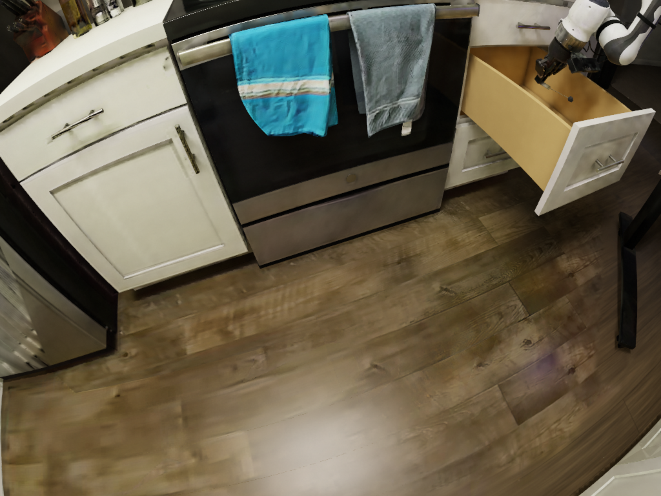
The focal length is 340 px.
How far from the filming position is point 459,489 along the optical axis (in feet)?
2.483

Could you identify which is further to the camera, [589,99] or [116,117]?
[589,99]

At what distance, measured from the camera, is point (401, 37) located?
65.9 centimetres

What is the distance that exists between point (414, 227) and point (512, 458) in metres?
0.909

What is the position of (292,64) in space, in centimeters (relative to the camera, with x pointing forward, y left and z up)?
(64.5, 8.0, 38.3)

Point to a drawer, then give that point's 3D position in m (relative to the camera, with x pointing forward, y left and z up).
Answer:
(132, 99), at (0.643, 0.452, 0.337)

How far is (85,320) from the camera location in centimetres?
94.3

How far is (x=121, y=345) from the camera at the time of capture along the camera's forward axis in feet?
3.629

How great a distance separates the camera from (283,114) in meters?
0.739

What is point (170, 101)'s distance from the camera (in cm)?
68.7

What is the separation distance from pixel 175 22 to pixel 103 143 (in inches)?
13.66

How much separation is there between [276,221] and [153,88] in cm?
57.1

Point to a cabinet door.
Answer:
[106,201]

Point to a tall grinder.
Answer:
(95, 6)

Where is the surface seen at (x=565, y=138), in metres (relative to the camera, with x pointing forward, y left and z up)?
(0.648, -0.552, 0.257)

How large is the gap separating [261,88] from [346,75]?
0.229 meters

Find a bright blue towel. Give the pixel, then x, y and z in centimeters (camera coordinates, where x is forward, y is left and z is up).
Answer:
(277, 77), at (66.1, 11.1, 36.0)

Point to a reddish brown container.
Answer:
(49, 27)

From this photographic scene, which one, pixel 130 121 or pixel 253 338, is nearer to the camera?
pixel 130 121

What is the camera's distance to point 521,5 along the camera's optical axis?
0.723 m

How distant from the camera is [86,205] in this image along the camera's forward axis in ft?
2.627

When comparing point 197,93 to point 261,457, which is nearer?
point 197,93

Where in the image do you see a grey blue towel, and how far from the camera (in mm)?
(382, 35), 644 mm
